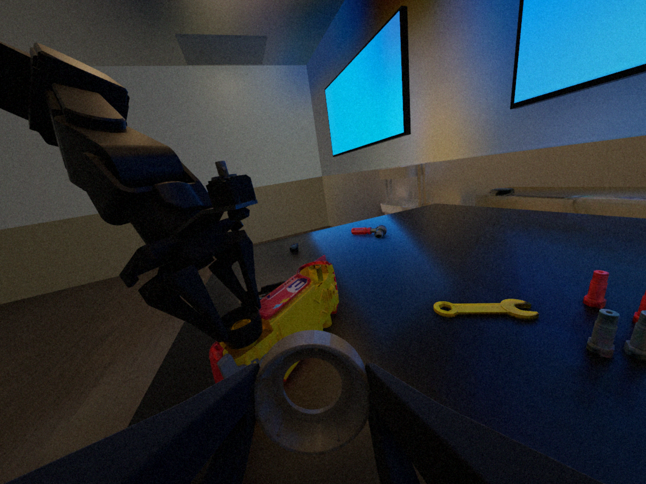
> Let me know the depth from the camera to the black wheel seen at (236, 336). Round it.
20 cm
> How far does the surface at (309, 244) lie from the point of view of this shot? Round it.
82 cm
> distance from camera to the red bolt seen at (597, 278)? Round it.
32 cm
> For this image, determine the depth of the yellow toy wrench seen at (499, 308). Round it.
35 cm
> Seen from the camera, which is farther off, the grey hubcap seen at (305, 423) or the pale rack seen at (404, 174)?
The pale rack
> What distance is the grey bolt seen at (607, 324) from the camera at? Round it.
25 cm
